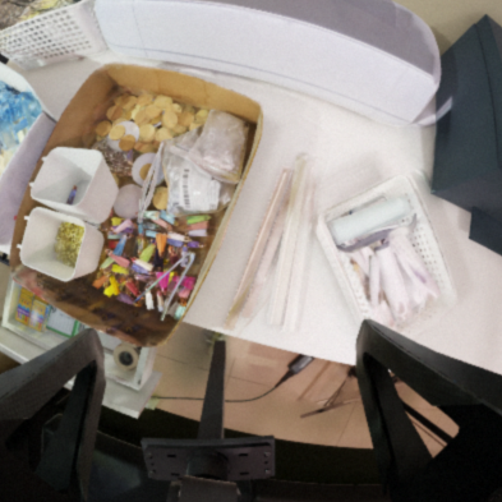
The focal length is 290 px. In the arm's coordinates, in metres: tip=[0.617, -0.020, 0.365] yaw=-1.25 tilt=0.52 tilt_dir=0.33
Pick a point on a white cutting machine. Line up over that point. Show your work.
White cutting machine: at (286, 30)
Spot straight below the gripper: (227, 287)
Gap right in the image ≈ 0.082 m
Gap up in the image ≈ 0.319 m
Image right, in the arm's axes = (cos(yaw), sin(yaw)) = (cos(-1.25), sin(-1.25)) = (0.315, -0.949)
Image up, in the arm's axes = (-sin(yaw), cos(yaw)) = (0.949, 0.315)
Move = gap right × image right + gap up × image up = 0.082 × (0.315, -0.949) + 0.319 × (0.949, 0.315) = (0.329, 0.023) m
Goal = tip + move = (0.617, -0.020) + (0.329, 0.023) = (0.946, 0.003) m
Length of the move = √(0.329² + 0.023²) = 0.330 m
Already lined up (within 0.02 m)? 0.330 ≥ 0.02, so no
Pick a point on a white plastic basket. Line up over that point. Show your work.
White plastic basket: at (395, 188)
Spot straight below the gripper: (227, 287)
Gap right in the image ≈ 0.250 m
Gap up in the image ≈ 0.135 m
Image right, in the arm's axes = (cos(yaw), sin(yaw)) = (cos(-1.25), sin(-1.25)) = (0.315, -0.949)
Image up, in the arm's axes = (-sin(yaw), cos(yaw)) = (0.949, 0.315)
Move = gap right × image right + gap up × image up = 0.250 × (0.315, -0.949) + 0.135 × (0.949, 0.315) = (0.207, -0.195) m
Goal = tip + move = (0.617, -0.020) + (0.207, -0.195) = (0.824, -0.215) m
Length of the move = √(0.207² + (-0.195)²) = 0.284 m
Already lined up (within 0.02 m)? 0.284 ≥ 0.02, so no
